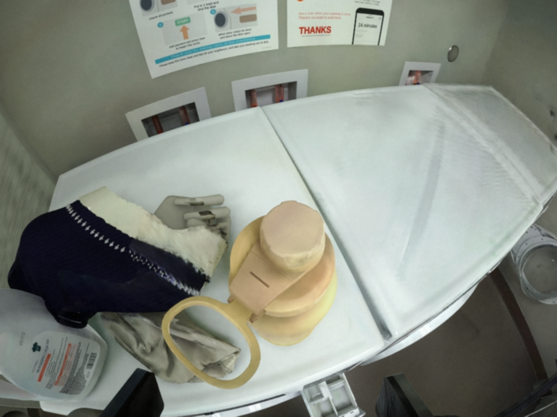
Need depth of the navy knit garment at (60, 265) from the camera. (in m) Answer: 0.229m
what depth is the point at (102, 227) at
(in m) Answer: 0.287m
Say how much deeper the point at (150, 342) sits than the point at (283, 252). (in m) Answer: 0.147m
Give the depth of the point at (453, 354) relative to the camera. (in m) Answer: 1.138m
